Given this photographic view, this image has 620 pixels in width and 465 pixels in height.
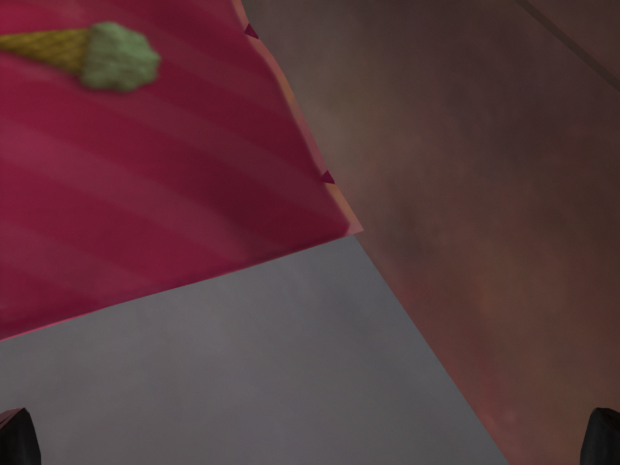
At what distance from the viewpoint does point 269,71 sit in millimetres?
110

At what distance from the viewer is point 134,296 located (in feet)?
0.284

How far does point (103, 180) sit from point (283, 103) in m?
0.037

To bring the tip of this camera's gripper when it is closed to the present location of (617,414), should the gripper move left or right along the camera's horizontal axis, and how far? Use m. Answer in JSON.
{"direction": "right", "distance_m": 0.052}

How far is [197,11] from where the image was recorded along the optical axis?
11.0cm

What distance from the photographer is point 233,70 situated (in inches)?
4.25

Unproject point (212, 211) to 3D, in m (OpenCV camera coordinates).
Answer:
(-0.016, -0.004, 0.095)

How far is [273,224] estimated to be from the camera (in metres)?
0.099

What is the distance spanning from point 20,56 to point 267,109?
0.136 feet

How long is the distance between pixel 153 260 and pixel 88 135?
0.074 ft

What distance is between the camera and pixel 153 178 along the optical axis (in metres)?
0.092

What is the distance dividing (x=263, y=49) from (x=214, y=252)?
0.146ft

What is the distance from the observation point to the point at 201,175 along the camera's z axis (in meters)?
0.095

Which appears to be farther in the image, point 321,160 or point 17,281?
point 321,160

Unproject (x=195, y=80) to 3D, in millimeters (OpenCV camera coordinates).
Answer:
(-21, -27, 103)

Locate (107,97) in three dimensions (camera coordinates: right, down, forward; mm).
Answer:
(-33, -22, 94)

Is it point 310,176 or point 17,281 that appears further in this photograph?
point 310,176

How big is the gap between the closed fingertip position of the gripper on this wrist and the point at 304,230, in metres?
0.037

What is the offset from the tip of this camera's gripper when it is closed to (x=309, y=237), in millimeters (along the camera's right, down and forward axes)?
(1, -35, 1)

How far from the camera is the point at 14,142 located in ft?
0.285

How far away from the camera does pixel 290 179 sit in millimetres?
103

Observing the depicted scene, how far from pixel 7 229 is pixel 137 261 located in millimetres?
19
